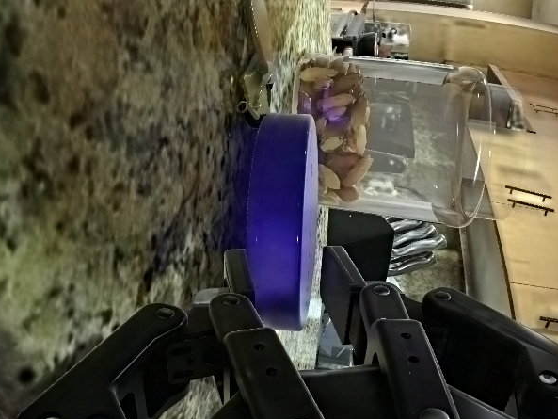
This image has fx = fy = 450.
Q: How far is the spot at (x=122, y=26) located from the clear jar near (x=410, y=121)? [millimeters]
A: Roughly 221 mm
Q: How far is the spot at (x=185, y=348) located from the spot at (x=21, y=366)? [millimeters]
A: Roughly 44 mm
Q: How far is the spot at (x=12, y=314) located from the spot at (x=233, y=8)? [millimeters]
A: Roughly 158 mm
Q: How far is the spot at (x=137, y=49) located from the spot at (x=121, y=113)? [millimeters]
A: Roughly 20 mm
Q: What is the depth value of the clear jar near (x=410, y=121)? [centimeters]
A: Roughly 29 cm
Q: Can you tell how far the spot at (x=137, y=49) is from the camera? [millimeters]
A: Roughly 116 mm
